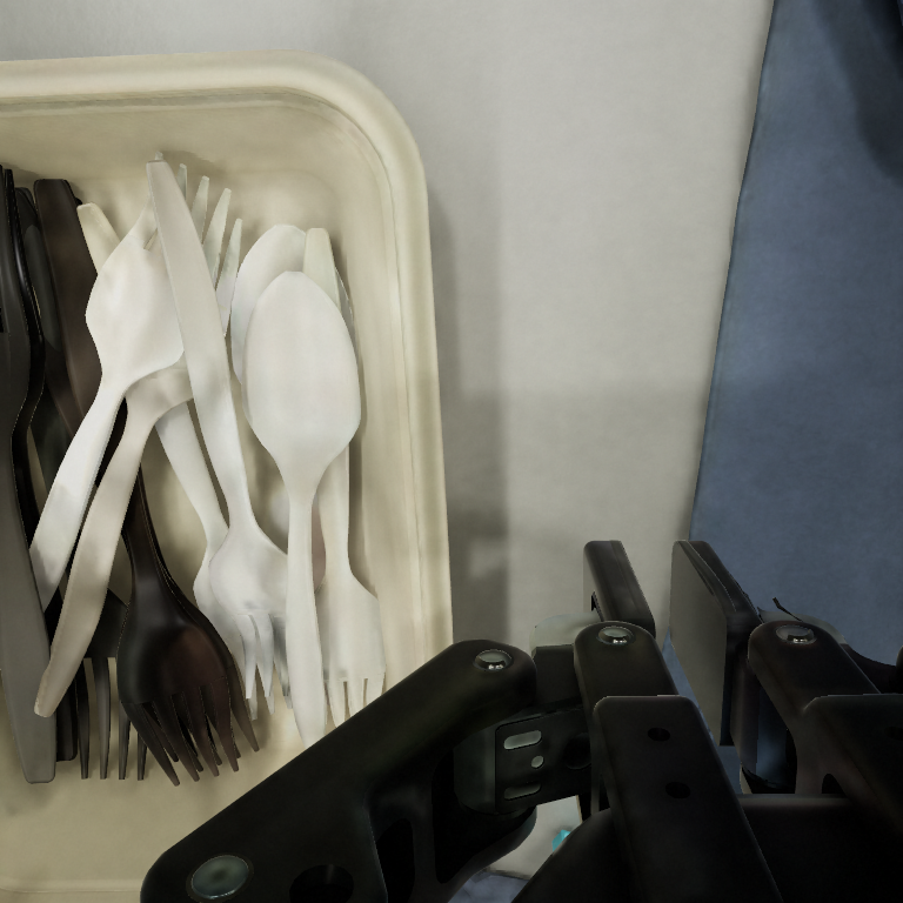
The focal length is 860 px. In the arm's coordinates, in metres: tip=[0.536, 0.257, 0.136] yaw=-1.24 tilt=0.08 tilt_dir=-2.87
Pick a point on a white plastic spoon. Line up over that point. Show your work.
White plastic spoon: pixel (309, 421)
Going straight down, the gripper lands at: (593, 450)
Gap right in the image ~ -0.075 m
Gap up in the image ~ 0.017 m
Image right, in the arm's axes = (cos(yaw), sin(yaw)) = (cos(-1.24), sin(-1.24)) = (0.325, -0.946)
Image up, in the arm's axes = (-sin(yaw), cos(yaw)) = (0.946, 0.325)
Move = gap right * image right + gap up * image up = -0.075 * (0.325, -0.946) + 0.017 * (0.946, 0.325) = (-0.008, 0.076) m
New position = tip + move = (0.536, 0.257) + (-0.008, 0.076) = (0.528, 0.333) m
Length of the move = sqrt((-0.008)**2 + 0.076**2) = 0.076 m
Lined up to begin with (within 0.02 m)? 0.076 >= 0.02, so no
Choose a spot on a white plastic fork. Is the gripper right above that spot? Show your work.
White plastic fork: pixel (247, 555)
Going straight down, the gripper lands at: (593, 450)
Gap right in the image ~ -0.098 m
Gap up in the image ~ -0.023 m
Image right, in the arm's axes = (cos(yaw), sin(yaw)) = (cos(-1.24), sin(-1.24)) = (0.325, -0.946)
Image up, in the arm's axes = (-sin(yaw), cos(yaw)) = (0.946, 0.325)
Move = gap right * image right + gap up * image up = -0.098 * (0.325, -0.946) + (-0.023) * (0.946, 0.325) = (-0.054, 0.085) m
New position = tip + move = (0.536, 0.257) + (-0.054, 0.085) = (0.482, 0.342) m
Length of the move = sqrt((-0.054)**2 + 0.085**2) = 0.101 m
Lined up (within 0.02 m)? 0.101 >= 0.02, so no
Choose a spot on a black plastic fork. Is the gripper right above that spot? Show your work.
Black plastic fork: pixel (156, 617)
Going straight down, the gripper lands at: (593, 450)
Gap right in the image ~ -0.122 m
Gap up in the image ~ -0.037 m
Image right, in the arm's axes = (cos(yaw), sin(yaw)) = (cos(-1.24), sin(-1.24)) = (0.325, -0.946)
Image up, in the arm's axes = (-sin(yaw), cos(yaw)) = (0.946, 0.325)
Move = gap right * image right + gap up * image up = -0.122 * (0.325, -0.946) + (-0.037) * (0.946, 0.325) = (-0.075, 0.103) m
New position = tip + move = (0.536, 0.257) + (-0.075, 0.103) = (0.461, 0.360) m
Length of the move = sqrt((-0.075)**2 + 0.103**2) = 0.127 m
Lined up (within 0.02 m)? 0.127 >= 0.02, so no
